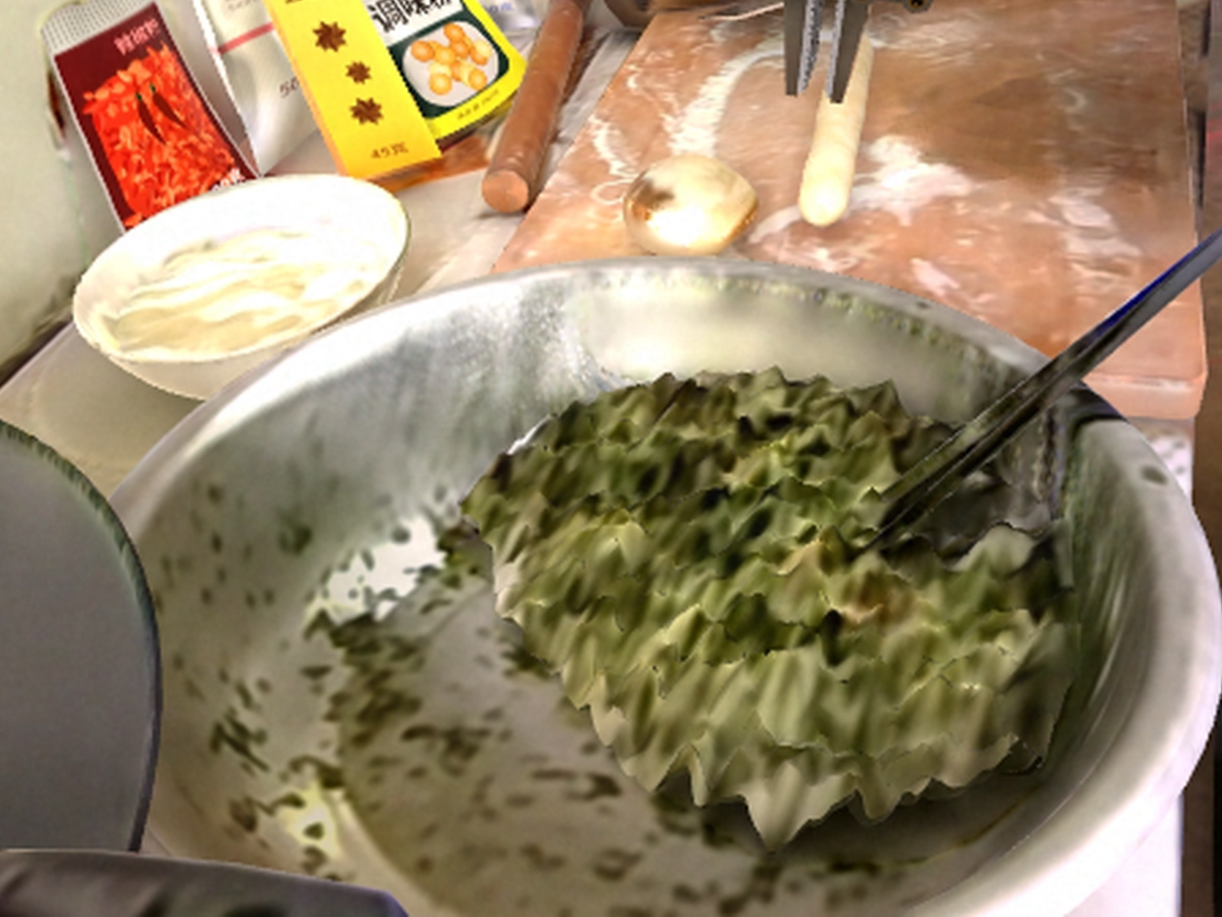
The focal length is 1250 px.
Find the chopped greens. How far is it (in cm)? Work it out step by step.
Pixel: (877, 700)
Opposite edges: (544, 668), (1047, 510)
Size in the image = sqrt((1047 - 544)**2 + (668 - 510)**2) = 527 px
True size ~ 17.7 cm
Depth = focal length * true size / size in the image = 1250 * 17.7 / 527 = 42.0 cm
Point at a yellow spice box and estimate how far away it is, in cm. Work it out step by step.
Pixel: (376, 134)
Opposite edges: (299, 86), (383, 44)
Size in the image = sqrt((383 - 299)**2 + (86 - 44)**2) = 94 px
True size ~ 5.9 cm
Depth = focal length * true size / size in the image = 1250 * 5.9 / 94 = 78.5 cm
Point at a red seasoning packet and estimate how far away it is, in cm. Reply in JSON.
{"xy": [151, 102], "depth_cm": 76.7}
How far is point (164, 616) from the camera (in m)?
0.44
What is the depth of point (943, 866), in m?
0.36
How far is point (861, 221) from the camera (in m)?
0.63
